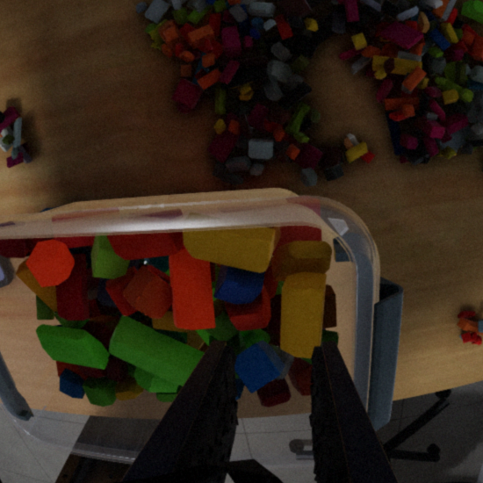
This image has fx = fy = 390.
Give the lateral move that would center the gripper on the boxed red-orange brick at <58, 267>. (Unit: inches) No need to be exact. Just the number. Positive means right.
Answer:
-5
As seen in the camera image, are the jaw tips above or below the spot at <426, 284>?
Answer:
below
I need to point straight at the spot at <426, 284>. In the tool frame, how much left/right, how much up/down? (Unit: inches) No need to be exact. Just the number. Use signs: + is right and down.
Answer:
[5, 1]
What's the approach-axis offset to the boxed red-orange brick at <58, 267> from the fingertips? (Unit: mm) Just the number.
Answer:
86
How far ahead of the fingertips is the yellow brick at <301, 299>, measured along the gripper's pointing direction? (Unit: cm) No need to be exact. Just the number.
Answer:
8
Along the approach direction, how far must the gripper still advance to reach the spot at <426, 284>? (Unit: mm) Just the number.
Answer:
208
